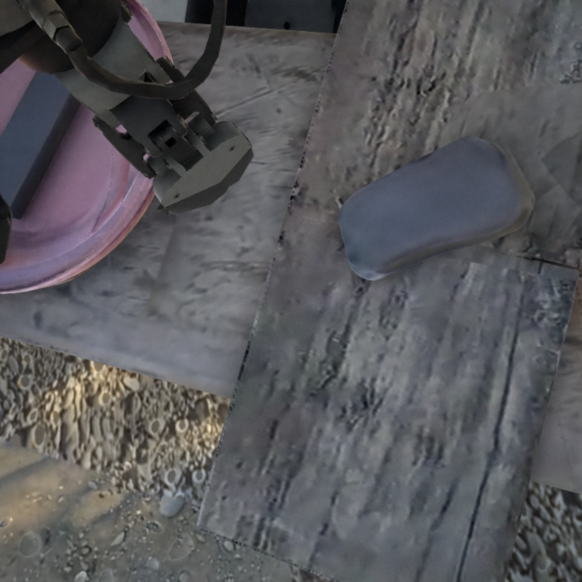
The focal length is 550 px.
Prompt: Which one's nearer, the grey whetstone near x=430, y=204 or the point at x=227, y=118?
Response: grey whetstone near x=430, y=204

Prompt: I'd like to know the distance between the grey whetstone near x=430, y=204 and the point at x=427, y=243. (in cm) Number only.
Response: 2.6

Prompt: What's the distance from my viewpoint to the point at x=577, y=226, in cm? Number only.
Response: 36.5

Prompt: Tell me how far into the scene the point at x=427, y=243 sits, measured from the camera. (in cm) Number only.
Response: 35.4

